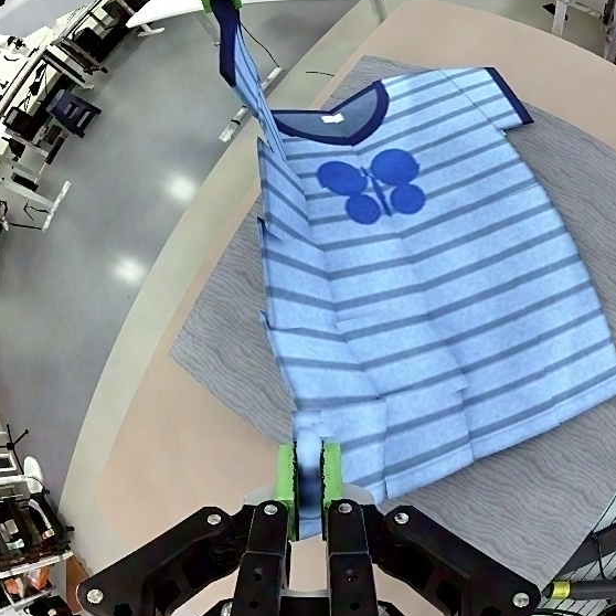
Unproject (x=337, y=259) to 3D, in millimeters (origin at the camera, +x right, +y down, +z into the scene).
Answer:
(24, -40, 274)

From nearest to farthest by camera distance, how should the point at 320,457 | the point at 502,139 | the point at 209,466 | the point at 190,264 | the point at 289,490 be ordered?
the point at 289,490
the point at 320,457
the point at 502,139
the point at 209,466
the point at 190,264

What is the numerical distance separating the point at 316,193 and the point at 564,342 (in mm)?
253

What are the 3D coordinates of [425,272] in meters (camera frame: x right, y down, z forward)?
(0.100, -0.031, 0.273)

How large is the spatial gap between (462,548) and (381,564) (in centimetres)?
3.1

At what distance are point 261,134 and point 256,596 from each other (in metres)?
1.91

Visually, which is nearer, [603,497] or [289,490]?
[289,490]

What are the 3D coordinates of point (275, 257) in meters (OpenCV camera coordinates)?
(-0.021, -0.033, 0.218)

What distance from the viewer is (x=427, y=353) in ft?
0.81

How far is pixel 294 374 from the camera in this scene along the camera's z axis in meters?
0.18

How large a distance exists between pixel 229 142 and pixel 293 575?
1.94 m

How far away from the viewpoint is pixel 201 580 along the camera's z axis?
8.5 centimetres

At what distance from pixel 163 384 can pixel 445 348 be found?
15.35 inches

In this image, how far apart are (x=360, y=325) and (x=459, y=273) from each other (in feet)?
0.32

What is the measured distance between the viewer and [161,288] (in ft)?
5.47

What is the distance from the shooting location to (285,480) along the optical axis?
11.6cm

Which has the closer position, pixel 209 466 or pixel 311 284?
pixel 311 284

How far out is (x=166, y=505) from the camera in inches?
16.55

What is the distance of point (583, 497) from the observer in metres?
0.19

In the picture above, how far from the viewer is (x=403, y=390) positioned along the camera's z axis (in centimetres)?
22.8

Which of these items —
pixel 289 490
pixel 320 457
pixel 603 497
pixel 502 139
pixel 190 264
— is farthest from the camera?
pixel 190 264

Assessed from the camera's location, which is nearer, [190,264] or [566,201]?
[566,201]

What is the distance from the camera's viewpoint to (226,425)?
411mm
